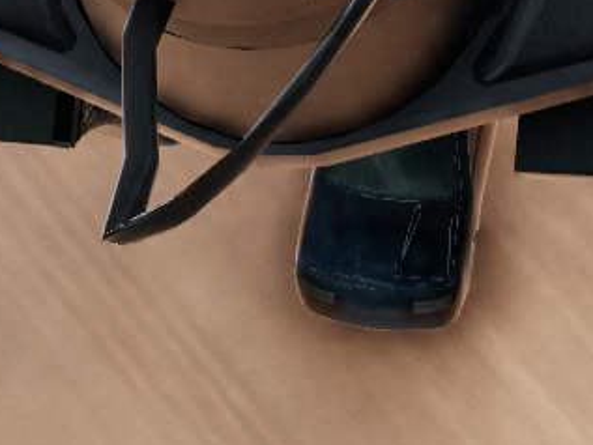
The distance from the camera to the spot at (287, 341) is 19 in.
From the lens, the spot at (251, 204) is about 20 in away.
The photo places the spot at (236, 391) at a depth of 19 in.
Of the spot at (2, 363) and the spot at (217, 4), the more remote from the camera is the spot at (2, 363).
Along the camera's viewing axis, the spot at (590, 440) is 19 in out.
The distance between the lens and the spot at (294, 200) is 20 in.
